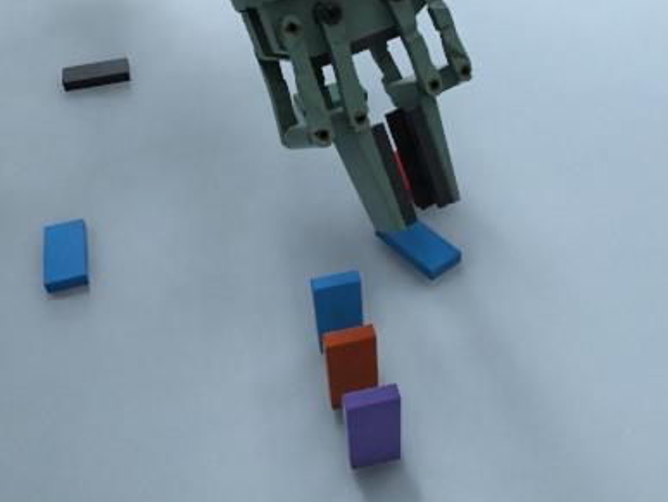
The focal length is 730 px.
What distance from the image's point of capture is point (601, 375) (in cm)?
31.3

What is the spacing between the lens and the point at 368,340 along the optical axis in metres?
0.281

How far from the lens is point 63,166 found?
1.448ft

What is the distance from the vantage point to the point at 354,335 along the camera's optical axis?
0.922ft

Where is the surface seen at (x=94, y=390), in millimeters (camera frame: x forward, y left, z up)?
(326, 106, -62)

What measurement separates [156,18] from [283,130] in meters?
0.293

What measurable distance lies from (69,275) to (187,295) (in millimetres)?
60

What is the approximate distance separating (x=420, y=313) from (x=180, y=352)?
113 mm

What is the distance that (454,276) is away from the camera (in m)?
0.359

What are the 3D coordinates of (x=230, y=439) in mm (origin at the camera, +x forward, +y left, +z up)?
(304, 43, -78)

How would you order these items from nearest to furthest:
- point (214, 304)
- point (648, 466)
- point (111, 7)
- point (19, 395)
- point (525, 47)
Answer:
point (648, 466)
point (19, 395)
point (214, 304)
point (525, 47)
point (111, 7)

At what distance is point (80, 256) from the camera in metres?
0.376

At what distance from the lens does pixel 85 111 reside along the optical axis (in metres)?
0.482

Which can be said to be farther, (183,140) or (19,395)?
(183,140)

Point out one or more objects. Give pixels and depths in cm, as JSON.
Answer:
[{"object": "blue domino", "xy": [416, 238], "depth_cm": 36.9}, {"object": "black domino", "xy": [87, 80], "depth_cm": 49.7}, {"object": "orange-red domino", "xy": [344, 357], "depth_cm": 28.5}, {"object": "purple domino", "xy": [363, 418], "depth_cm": 26.4}]

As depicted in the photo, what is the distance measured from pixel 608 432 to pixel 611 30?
0.334 metres

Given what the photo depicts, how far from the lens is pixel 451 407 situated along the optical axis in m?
0.307

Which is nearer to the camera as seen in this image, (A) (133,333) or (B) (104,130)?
(A) (133,333)
